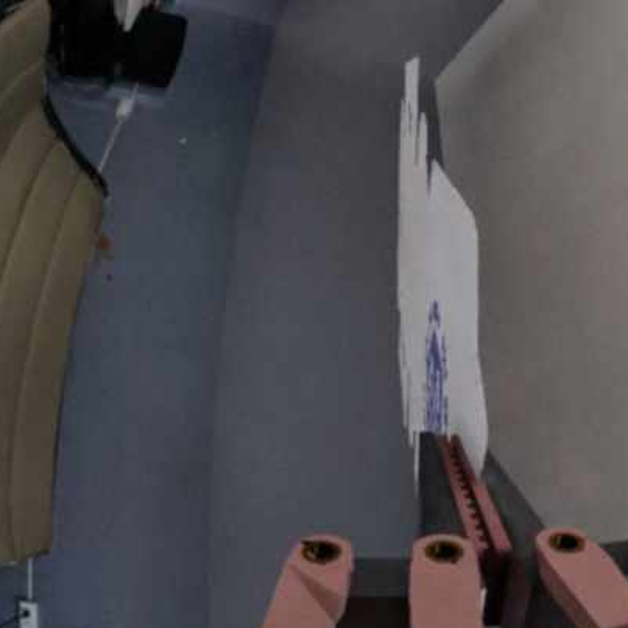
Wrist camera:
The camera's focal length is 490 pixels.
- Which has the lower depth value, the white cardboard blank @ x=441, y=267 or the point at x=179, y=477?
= white cardboard blank @ x=441, y=267
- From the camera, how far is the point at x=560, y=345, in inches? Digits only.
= 72.8
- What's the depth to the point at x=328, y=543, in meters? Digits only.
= 0.069
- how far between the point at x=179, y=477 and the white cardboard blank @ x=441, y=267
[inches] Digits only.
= 77.7
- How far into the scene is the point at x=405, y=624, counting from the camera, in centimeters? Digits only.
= 6.2
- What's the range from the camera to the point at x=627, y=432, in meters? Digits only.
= 1.436
